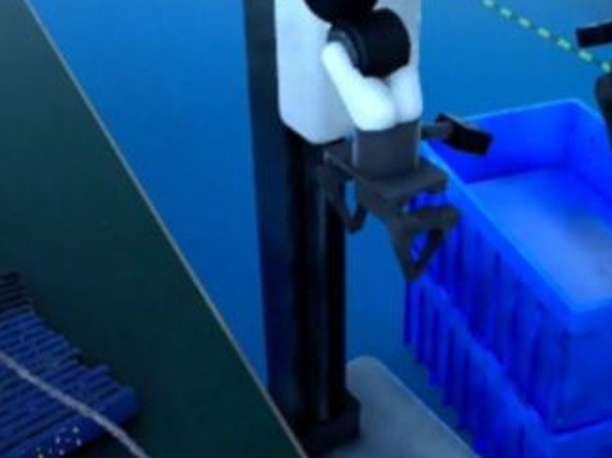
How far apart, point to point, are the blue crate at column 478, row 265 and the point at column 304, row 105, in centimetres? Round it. 71 centimetres
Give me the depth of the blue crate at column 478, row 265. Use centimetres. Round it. 168 centimetres
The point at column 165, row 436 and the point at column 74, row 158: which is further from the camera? the point at column 74, row 158
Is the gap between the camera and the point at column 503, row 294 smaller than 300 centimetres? yes
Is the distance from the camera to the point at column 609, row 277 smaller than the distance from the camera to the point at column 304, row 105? no
